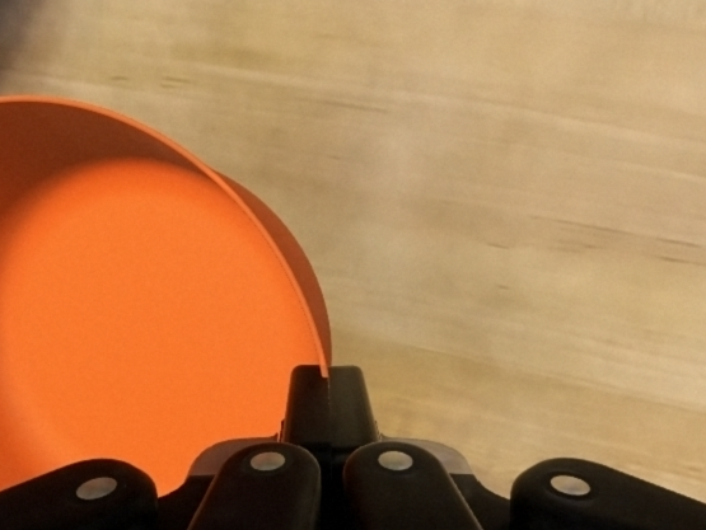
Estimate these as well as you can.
From the lens, the spot at pixel x=529, y=378 is about 24 cm away.
The distance separating the spot at pixel x=458, y=14 and the spot at pixel x=579, y=80 is roughly 5 cm.
From the lens, the spot at pixel x=546, y=351 is about 24 cm away.
In this image, the depth of the spot at pixel x=57, y=487 is roughly 7 cm.
In camera coordinates, the spot at pixel x=458, y=14 has a depth of 22 cm.
